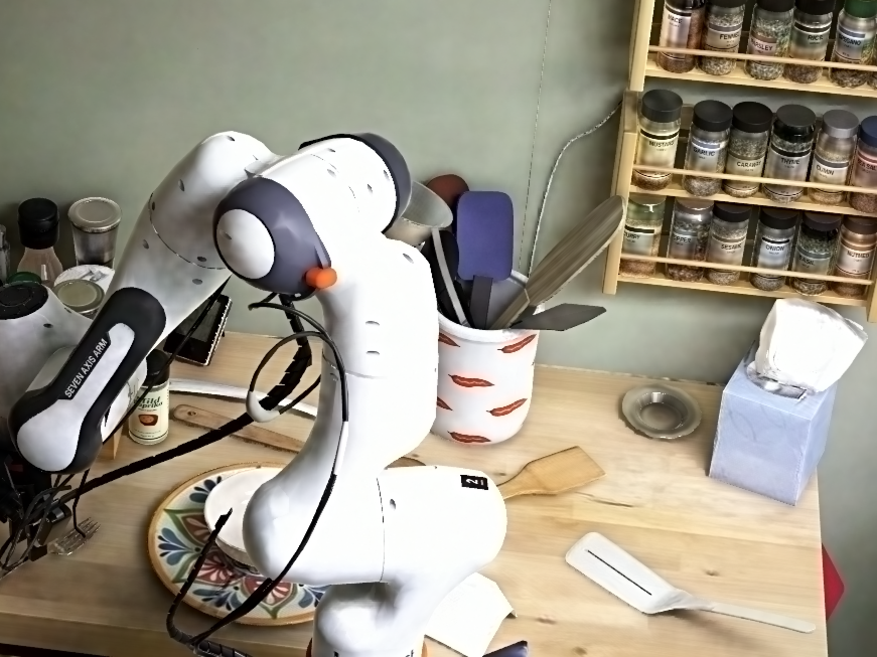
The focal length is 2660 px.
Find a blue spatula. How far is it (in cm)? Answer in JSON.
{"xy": [478, 259], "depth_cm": 315.9}
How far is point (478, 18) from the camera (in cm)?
302.7
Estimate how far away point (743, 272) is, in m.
3.149
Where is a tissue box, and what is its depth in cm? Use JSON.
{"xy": [757, 443], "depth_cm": 309.9}
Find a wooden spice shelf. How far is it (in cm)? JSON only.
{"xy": [627, 126], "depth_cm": 298.9}
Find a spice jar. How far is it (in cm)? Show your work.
Location: (845, 131)
Endpoints: (816, 143), (854, 151)
Size in pixels = √((854 - 816)² + (151 - 143)²) = 39 px
Real size ≈ 4.4 cm
Distance = focal length × real size / size in pixels = 2660 × 4.4 / 39 = 300.1 cm
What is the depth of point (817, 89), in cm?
295.6
